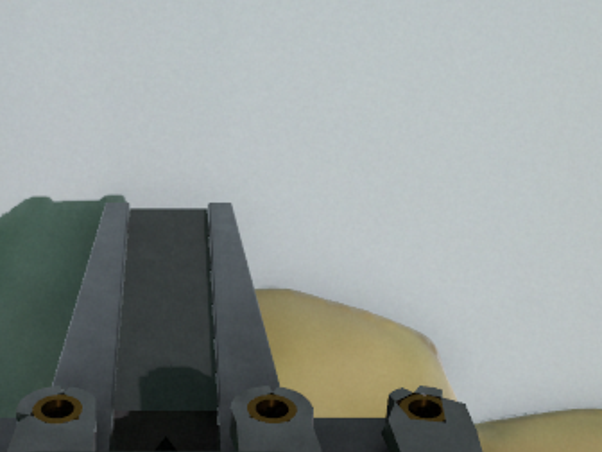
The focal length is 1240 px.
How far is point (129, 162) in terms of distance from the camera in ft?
0.798

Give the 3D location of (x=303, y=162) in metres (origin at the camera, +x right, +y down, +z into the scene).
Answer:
(0.001, -0.013, 0.260)

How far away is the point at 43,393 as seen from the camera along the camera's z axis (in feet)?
0.495

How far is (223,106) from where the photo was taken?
0.836ft

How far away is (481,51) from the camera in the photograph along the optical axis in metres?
0.287

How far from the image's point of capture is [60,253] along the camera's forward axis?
0.233 m

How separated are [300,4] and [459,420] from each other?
13.8cm

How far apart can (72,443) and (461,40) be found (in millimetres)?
170

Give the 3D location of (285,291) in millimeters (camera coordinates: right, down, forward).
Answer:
(-3, 13, 250)

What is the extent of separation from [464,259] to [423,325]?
0.018 m

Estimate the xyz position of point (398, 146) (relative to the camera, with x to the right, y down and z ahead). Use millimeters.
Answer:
(21, -17, 272)

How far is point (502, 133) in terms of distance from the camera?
284 millimetres

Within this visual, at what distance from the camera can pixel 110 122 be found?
243 millimetres

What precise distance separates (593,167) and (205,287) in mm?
134

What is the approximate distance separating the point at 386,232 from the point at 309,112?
0.030m

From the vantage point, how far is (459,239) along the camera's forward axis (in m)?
0.273

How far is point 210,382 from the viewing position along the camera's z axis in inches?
6.54
